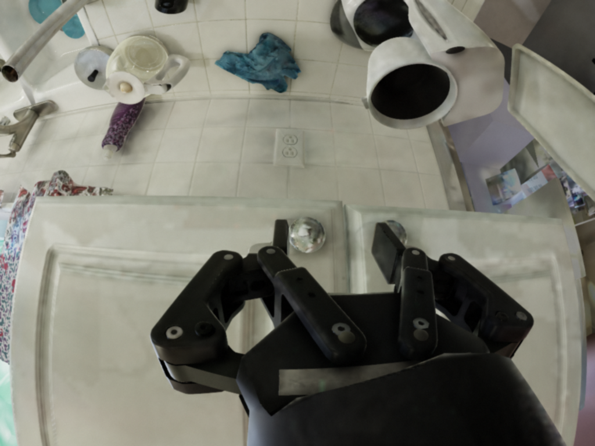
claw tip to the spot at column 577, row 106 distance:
0.352m.
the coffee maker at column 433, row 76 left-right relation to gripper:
Right.
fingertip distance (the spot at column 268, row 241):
0.081m.
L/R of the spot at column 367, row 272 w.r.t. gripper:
Right.
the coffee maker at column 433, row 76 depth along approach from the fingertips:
0.253m.
